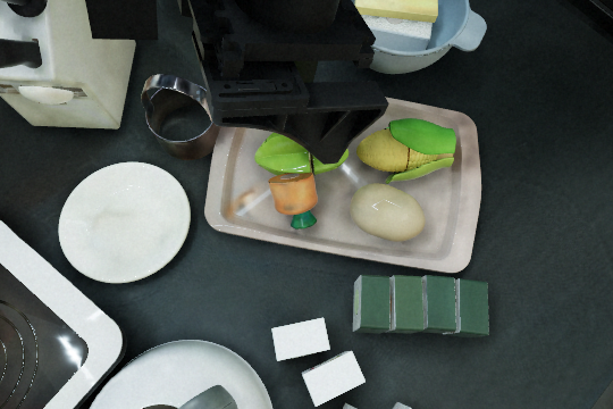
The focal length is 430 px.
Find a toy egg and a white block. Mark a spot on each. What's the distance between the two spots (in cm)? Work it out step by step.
Toy egg: pixel (388, 202), depth ≈ 31.7 cm
White block: pixel (308, 342), depth ≈ 28.8 cm
Difference in the image plane ≈ 11.1 cm
Depth difference = 31.7 − 28.8 = 2.9 cm
Straight-line distance = √(difference in the image plane² + depth difference²) = √(11.1² + 2.9²) = 11.5 cm
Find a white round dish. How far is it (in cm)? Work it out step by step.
Pixel: (119, 231)
Edges: (59, 222), (189, 222)
Apparent span = 189 − 59 = 130 px
Actual span ≈ 9.9 cm
Depth = focal length × actual span / apparent span = 430 × 9.9 / 130 = 32.7 cm
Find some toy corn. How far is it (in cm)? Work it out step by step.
Pixel: (436, 138)
Edges: (388, 126), (455, 146)
Apparent span = √((455 − 388)² + (146 − 126)²) = 70 px
Actual span ≈ 5.7 cm
Depth = focal length × actual span / apparent span = 430 × 5.7 / 70 = 35.0 cm
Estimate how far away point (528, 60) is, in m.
0.425
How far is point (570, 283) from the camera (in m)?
0.351
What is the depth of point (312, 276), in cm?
34.0
